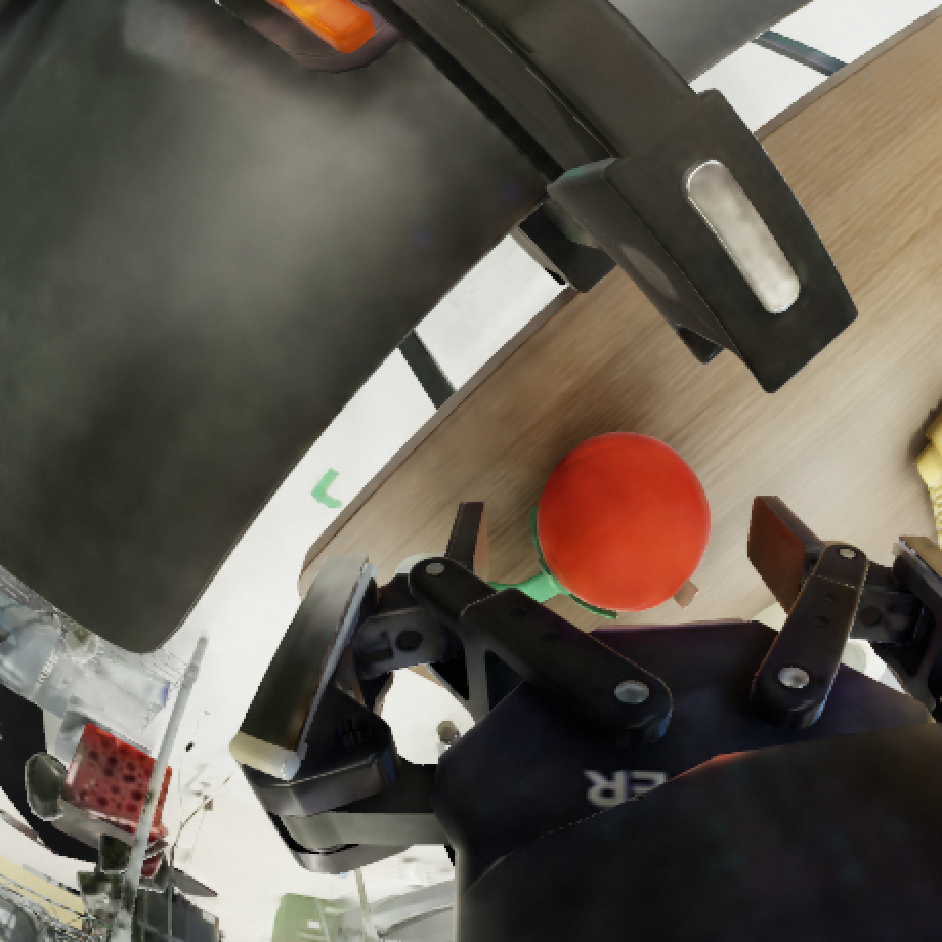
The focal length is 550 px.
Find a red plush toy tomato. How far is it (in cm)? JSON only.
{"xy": [627, 537], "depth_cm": 14.4}
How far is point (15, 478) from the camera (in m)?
0.084
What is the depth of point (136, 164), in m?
0.062
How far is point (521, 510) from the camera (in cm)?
19.2
